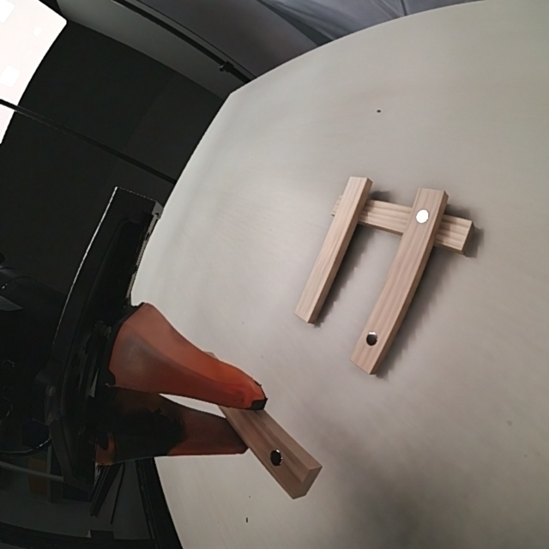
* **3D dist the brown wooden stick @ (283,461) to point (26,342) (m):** 0.111
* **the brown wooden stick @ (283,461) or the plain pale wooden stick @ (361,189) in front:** brown wooden stick
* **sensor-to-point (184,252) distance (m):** 0.484
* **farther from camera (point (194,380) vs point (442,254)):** point (442,254)
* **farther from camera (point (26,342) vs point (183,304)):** point (183,304)
